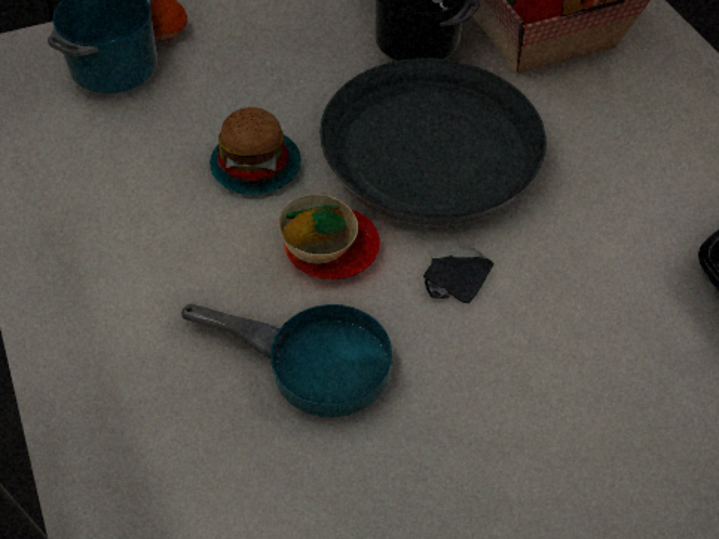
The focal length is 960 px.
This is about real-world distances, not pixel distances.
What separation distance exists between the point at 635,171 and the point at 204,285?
1.628 feet

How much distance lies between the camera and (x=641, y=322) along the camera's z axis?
3.123 feet

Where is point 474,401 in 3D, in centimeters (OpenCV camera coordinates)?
(10.7, 12.3, 89.1)

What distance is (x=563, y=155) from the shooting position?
3.593ft

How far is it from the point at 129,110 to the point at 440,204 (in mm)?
390

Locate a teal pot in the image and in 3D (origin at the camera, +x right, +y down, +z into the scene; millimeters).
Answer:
(103, 48), at (-291, -252, 1080)

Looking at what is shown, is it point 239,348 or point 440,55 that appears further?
point 440,55

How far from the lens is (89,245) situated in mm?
997

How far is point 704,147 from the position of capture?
1.107 meters

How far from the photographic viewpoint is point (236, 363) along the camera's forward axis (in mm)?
911

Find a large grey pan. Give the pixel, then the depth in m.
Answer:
(375, 137), 1.096 m

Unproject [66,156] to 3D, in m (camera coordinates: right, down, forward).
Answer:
(-0.334, -0.129, 1.078)

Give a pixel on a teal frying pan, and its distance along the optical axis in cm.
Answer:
(330, 371), 90.3 cm

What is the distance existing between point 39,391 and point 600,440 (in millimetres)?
520

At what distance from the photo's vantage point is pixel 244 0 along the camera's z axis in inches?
49.72

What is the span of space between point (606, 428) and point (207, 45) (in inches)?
26.85

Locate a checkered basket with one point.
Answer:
[495, 17]

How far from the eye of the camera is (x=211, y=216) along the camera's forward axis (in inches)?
40.43

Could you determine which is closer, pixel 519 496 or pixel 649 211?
pixel 519 496

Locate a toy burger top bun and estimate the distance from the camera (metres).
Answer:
(242, 131), 1.013 metres

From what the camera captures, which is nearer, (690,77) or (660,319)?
(660,319)

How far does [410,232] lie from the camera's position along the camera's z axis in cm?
101.8
